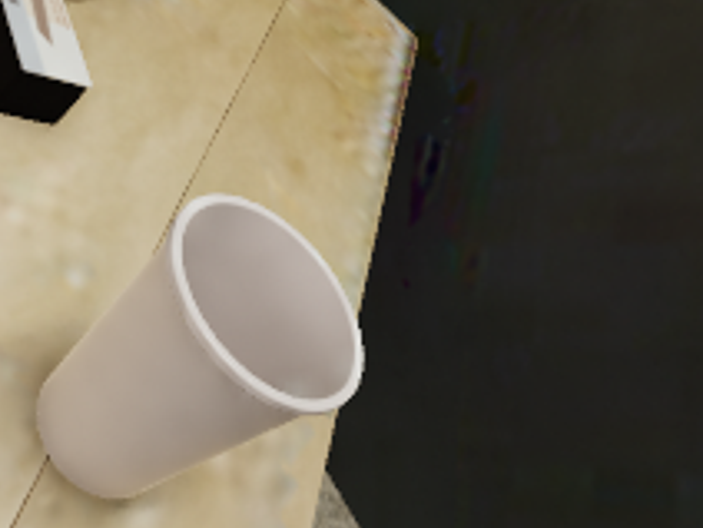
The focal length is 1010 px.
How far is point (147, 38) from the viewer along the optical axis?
71.1cm

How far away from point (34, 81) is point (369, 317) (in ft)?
2.53

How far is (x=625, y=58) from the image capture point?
1.08 meters

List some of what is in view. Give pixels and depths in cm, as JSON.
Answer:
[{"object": "plastic cup", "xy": [187, 356], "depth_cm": 38.1}]

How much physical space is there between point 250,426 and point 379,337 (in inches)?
33.96

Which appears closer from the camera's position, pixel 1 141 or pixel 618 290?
pixel 1 141

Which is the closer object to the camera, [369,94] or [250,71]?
[250,71]

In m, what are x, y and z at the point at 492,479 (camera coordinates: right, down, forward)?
(0.157, 0.249, 1.218)

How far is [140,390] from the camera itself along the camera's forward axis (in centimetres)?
39.9

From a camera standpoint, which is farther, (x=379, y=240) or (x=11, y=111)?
(x=379, y=240)

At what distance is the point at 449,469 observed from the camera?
1243 mm

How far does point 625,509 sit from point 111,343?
0.86 m

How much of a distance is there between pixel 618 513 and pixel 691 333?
0.21 m

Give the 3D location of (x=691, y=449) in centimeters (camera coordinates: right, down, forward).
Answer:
(33.5, 18.8, 110.6)

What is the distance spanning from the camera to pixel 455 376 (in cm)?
122.1

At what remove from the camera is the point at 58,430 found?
0.44 metres

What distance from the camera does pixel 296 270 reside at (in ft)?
1.50

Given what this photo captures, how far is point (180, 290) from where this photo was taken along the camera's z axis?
14.69 inches
